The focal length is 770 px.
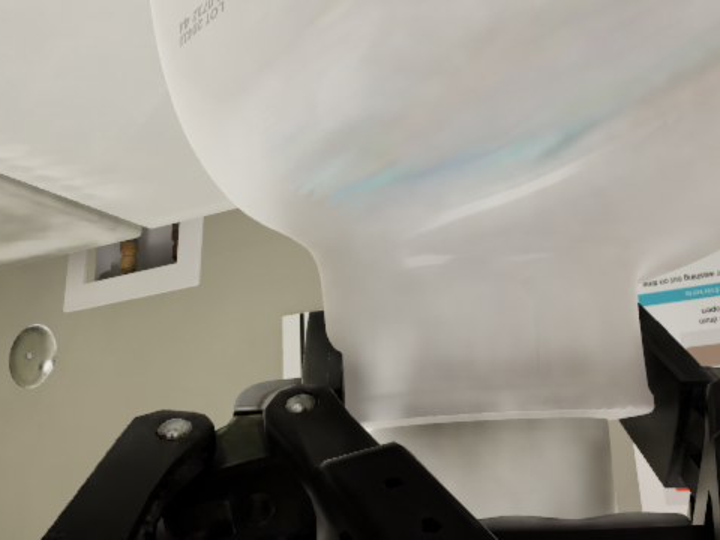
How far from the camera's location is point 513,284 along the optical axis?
12.7 centimetres

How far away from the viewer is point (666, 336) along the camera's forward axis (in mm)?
148

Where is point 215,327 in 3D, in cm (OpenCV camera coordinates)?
(-21.6, 8.6, 115.0)

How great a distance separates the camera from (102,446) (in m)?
1.212

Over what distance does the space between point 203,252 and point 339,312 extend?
108.0cm

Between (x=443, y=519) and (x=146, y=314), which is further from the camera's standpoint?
(x=146, y=314)

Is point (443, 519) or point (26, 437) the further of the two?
point (26, 437)

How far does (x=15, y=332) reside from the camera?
54.07 inches

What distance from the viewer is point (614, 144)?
111 millimetres

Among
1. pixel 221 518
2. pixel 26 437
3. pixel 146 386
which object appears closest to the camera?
pixel 221 518

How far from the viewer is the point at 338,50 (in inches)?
5.12

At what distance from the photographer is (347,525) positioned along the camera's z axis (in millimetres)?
93

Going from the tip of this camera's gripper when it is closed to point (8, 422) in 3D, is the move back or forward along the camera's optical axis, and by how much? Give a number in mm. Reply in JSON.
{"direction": "forward", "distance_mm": 1161}

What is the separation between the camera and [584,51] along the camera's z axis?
11.7 centimetres

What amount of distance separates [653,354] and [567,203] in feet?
0.134

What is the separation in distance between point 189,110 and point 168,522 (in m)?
0.083

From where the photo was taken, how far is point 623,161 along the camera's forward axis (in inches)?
4.41

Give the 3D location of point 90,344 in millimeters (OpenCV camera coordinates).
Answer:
(-444, 122, 1273)

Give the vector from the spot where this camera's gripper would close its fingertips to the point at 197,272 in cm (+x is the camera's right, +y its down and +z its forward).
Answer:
(-27.4, -1.2, 101.4)

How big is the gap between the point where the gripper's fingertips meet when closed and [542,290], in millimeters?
45

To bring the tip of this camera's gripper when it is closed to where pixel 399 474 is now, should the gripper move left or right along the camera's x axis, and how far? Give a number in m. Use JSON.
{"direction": "left", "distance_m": 0.019}

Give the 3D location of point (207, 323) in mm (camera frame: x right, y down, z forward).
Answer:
(-229, 80, 1159)

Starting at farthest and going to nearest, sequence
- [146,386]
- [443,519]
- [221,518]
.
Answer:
[146,386]
[221,518]
[443,519]

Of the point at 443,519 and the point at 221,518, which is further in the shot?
the point at 221,518

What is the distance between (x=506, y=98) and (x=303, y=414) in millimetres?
59

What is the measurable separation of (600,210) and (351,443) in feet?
0.179

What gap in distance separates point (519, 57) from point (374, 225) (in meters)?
0.036
